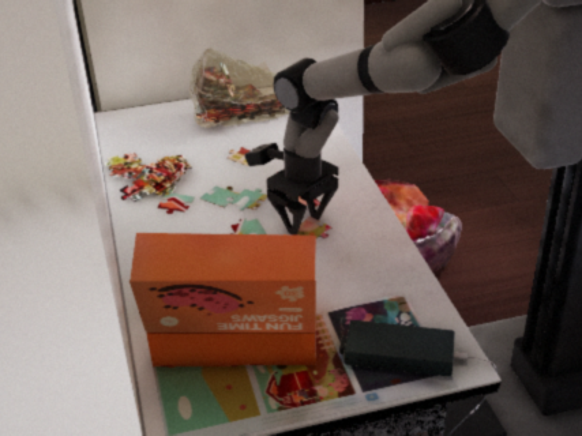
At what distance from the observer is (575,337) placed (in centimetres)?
166.9

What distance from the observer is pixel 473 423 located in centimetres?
173.0

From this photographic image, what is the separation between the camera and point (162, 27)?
1652 millimetres

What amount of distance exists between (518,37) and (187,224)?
23.80 inches

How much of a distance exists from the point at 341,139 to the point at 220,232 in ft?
1.15

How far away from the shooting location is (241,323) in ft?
3.50

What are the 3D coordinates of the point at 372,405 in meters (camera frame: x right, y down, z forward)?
(0.102, 0.234, 1.060)

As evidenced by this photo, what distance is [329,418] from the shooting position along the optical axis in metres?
1.04

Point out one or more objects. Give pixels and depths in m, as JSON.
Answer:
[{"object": "orange puzzle box", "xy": [262, 320], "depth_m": 1.062}, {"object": "dark rectangular block", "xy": [368, 342], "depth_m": 1.113}]

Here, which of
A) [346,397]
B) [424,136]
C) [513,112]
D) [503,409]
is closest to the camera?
[346,397]

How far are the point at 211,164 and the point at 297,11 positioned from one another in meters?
0.39

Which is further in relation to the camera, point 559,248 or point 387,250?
point 559,248

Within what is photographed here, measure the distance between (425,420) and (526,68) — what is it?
578 mm

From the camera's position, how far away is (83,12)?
1.59 m

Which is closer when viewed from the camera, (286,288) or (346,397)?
(286,288)

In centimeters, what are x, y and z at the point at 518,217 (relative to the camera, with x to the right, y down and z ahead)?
(70.8, -0.2, 264.4)

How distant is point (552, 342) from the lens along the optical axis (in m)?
1.68

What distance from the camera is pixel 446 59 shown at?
1.01 m
